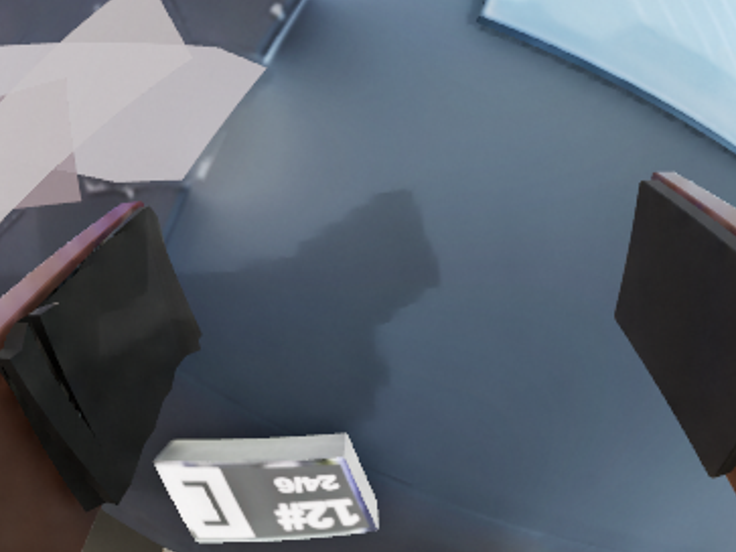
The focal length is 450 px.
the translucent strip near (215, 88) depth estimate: 11.2cm
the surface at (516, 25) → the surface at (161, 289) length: 10.7cm
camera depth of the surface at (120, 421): 5.0cm
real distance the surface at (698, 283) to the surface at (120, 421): 7.4cm
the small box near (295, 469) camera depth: 11.3cm
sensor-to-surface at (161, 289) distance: 6.5cm
